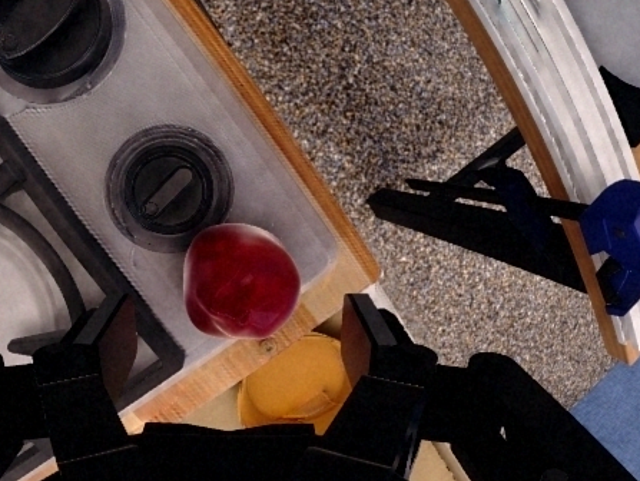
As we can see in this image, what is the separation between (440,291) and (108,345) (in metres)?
0.775

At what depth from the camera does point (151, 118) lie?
0.587 ft

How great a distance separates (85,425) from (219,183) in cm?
12.8

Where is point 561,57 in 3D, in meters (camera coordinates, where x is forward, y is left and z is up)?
(0.215, -0.118, 0.086)

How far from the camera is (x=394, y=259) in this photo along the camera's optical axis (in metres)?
0.813

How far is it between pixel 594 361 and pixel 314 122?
0.796 m

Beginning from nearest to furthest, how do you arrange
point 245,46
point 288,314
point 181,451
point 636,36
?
1. point 181,451
2. point 288,314
3. point 636,36
4. point 245,46

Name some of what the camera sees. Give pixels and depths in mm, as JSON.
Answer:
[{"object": "stove knob", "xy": [53, 10], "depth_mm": 143}]

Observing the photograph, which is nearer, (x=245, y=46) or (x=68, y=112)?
(x=68, y=112)

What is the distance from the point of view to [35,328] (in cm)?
17.4

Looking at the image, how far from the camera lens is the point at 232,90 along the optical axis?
0.646ft

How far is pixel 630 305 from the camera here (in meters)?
0.242

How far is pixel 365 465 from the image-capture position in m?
0.065

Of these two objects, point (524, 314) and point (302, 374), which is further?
point (524, 314)

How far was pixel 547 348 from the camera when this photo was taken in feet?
3.080

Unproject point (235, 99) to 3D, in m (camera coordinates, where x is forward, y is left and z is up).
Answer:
(0.192, 0.032, 0.056)

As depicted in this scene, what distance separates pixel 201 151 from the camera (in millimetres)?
184

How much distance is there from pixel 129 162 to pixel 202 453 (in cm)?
12.8
